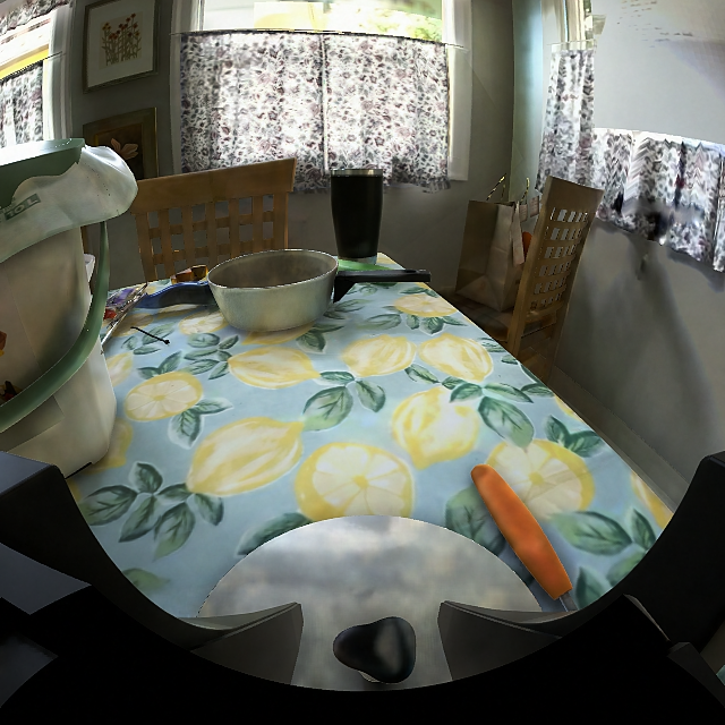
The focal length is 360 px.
Should the hand be moved left or right to match up with the bin liner bag at <31, 206>? Tell me briefly.
Answer:
Looks like left.
wrist cam says up or down from the tool axis for the saucepan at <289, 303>? Tell me briefly.
Answer:
Up, in the camera frame.
If I wanted my jaws lined up with the slotted turner, how far would I slide sideways? Tell me briefly.
Answer:
Best guess: 78 mm right.
fingers to the spot at <30, 342> how far
Tell me briefly.
Answer:
About 222 mm straight-line.
Which way should the end effector shift to line up with the saucepan, left or right? Tell me briefly.
Answer:
Going by the photo, left.
